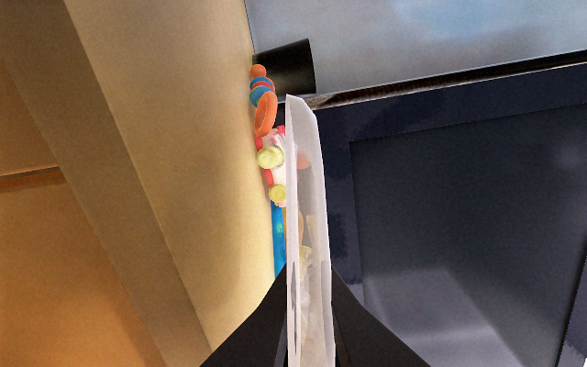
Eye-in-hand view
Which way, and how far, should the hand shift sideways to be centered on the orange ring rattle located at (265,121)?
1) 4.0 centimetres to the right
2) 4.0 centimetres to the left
2
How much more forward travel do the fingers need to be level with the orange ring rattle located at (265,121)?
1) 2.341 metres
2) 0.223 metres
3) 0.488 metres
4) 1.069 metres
2
